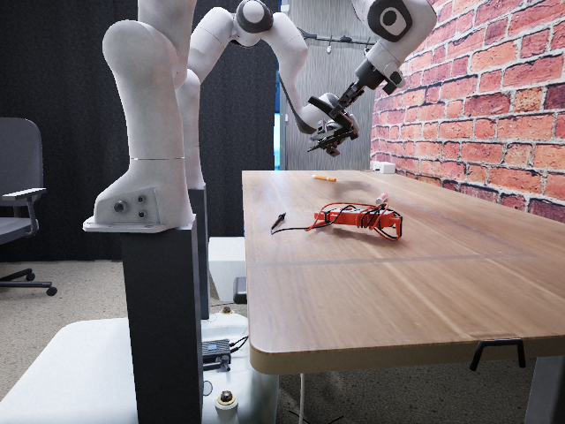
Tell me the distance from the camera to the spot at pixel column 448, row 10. 1253 millimetres
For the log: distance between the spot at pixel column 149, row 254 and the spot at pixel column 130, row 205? 108 millimetres
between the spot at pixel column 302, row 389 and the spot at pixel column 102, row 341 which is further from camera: the spot at pixel column 102, row 341
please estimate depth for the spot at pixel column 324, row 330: 369 millimetres
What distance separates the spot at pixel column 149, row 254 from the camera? 736 millimetres
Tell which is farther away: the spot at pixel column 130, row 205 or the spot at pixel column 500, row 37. the spot at pixel column 500, row 37
